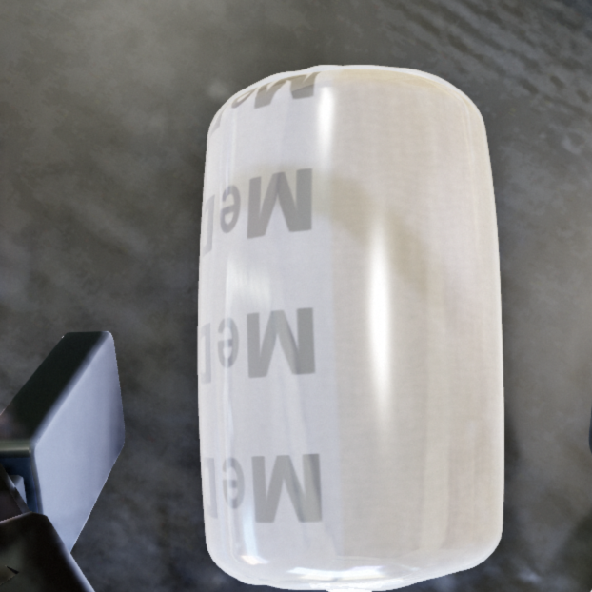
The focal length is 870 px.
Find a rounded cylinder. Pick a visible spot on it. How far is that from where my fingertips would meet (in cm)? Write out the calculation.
Where the fingertips would meet: at (354, 357), depth: about 15.2 cm
Rounded cylinder: at (348, 491), depth: about 12.3 cm
Forward = object depth - fingertip depth = 12.3 - 15.2 = -2.9 cm
Right of the fingertips: about 0.0 cm
Down from the fingertips: about 1.7 cm
Straight-line distance = sqrt(forward^2 + right^2 + down^2) = sqrt((-2.9)^2 + 0.0^2 + 1.7^2) = 3.4 cm
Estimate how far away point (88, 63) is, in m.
0.184
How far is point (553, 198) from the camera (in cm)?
18.0
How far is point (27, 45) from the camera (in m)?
0.184
